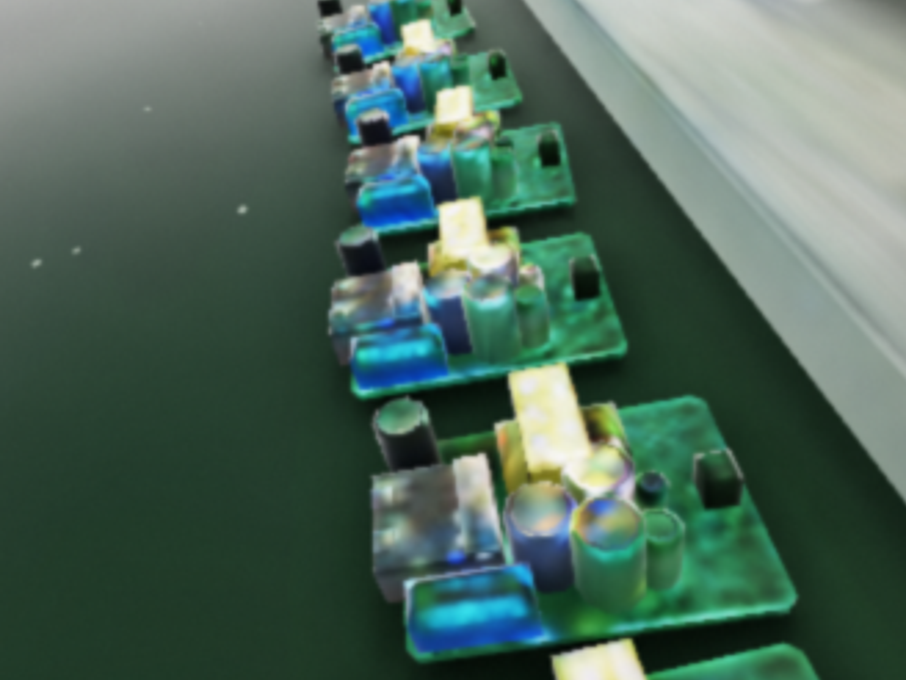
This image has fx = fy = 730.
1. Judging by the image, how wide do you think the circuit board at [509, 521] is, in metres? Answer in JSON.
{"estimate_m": 0.042}
